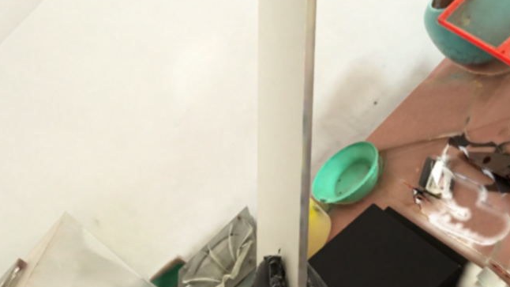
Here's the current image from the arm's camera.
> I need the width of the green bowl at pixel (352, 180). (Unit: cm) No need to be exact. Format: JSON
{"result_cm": 11}
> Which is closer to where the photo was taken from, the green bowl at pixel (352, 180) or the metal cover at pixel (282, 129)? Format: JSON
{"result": "metal cover"}
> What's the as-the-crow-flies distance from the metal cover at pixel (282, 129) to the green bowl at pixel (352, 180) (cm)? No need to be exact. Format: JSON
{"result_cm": 63}
